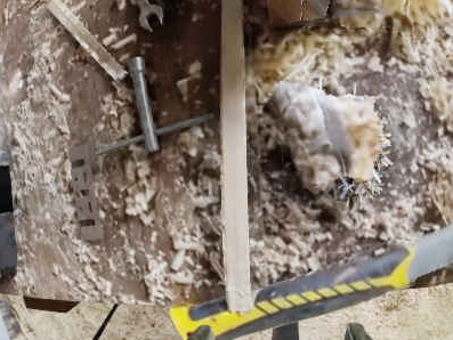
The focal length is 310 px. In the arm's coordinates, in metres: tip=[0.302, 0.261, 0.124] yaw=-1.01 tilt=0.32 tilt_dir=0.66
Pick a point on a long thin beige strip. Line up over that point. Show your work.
Long thin beige strip: pixel (235, 291)
Going straight down, the gripper lands at: (285, 234)
Gap right in the image ≈ -0.036 m
Gap up in the image ≈ -0.035 m
Image right, in the arm's axes = (cos(yaw), sin(yaw)) = (cos(-1.01), sin(-1.01)) = (0.532, -0.847)
Image up, in the arm's axes = (-sin(yaw), cos(yaw)) = (0.847, 0.532)
Move = gap right * image right + gap up * image up = -0.036 * (0.532, -0.847) + (-0.035) * (0.847, 0.532) = (-0.049, 0.012) m
Goal = tip + move = (0.302, 0.261) + (-0.049, 0.012) = (0.253, 0.273) m
Length of the move = sqrt((-0.049)^2 + 0.012^2) = 0.050 m
Lined up to begin with (within 0.02 m)? 0.050 >= 0.02, so no
